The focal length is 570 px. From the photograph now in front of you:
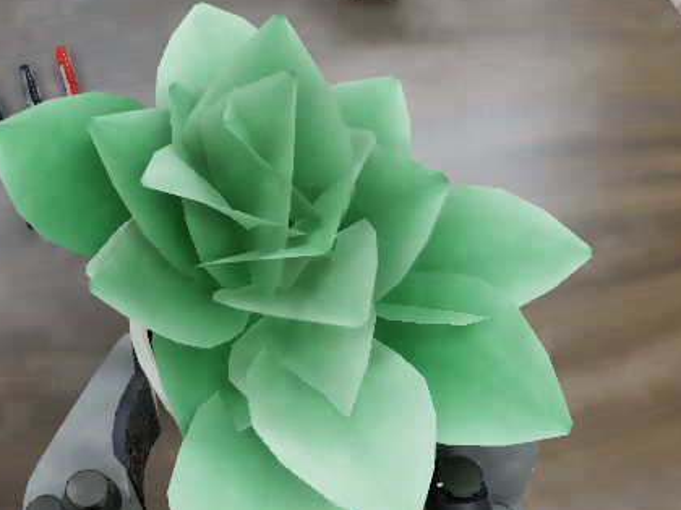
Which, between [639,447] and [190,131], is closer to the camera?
[190,131]

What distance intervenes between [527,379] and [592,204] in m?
0.326

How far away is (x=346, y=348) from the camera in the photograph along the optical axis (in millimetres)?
89

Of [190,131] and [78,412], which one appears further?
[78,412]

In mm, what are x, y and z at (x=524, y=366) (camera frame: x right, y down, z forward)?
(28, 17, 82)

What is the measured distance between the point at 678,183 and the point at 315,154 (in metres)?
0.404

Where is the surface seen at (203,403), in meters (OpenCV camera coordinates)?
(-0.021, 0.023, 0.085)

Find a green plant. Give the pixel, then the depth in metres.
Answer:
(260, 267), 0.083 metres

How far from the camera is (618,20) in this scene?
1.530 ft

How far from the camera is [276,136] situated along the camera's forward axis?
70 mm

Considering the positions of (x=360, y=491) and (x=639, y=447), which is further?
(x=639, y=447)

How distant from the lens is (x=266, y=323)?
10.3 centimetres

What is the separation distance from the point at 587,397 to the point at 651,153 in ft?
0.672

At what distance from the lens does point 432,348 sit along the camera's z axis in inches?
3.54

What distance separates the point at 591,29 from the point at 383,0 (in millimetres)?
191

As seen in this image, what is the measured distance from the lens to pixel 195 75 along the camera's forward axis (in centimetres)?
10.7

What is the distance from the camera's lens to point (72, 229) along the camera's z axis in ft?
0.315

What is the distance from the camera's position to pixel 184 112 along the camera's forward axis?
78 mm
